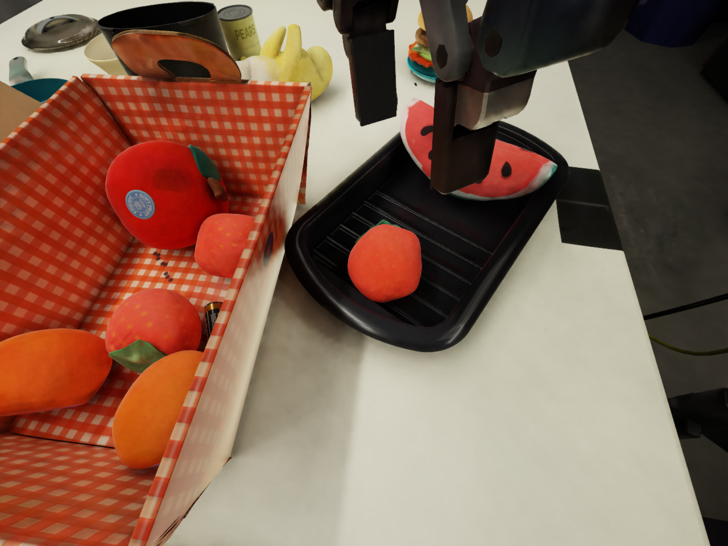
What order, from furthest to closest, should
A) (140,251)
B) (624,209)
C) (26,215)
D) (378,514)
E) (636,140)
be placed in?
(636,140) > (624,209) > (140,251) > (26,215) > (378,514)

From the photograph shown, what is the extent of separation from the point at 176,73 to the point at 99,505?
0.357 m

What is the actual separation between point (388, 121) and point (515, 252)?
8.89 inches

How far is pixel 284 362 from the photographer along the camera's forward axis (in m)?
0.216

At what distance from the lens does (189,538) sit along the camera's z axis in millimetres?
168

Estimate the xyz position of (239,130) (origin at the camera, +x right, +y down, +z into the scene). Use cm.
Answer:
(-9.9, -11.4, 24.6)

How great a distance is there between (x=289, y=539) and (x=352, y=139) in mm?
344

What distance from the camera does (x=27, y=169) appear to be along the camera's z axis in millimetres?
197

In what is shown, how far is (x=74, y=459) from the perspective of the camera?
15.3 cm

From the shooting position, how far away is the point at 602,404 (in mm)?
198

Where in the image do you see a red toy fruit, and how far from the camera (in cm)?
(162, 186), 20.7 cm

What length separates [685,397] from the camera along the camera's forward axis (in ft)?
0.959

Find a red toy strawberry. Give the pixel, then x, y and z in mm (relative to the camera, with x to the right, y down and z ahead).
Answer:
(128, 333), at (-129, 33, 169)

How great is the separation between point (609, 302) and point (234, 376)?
0.874ft

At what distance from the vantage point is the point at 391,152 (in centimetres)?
28.3

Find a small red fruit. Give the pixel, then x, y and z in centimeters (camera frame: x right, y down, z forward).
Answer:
(389, 254), at (1.6, -1.2, 20.0)

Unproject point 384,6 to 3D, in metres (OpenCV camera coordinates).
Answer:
(0.009, -0.115, 0.133)

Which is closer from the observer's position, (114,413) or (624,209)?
(114,413)

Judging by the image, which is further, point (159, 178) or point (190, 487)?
point (159, 178)

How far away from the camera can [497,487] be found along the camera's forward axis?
6.95 inches
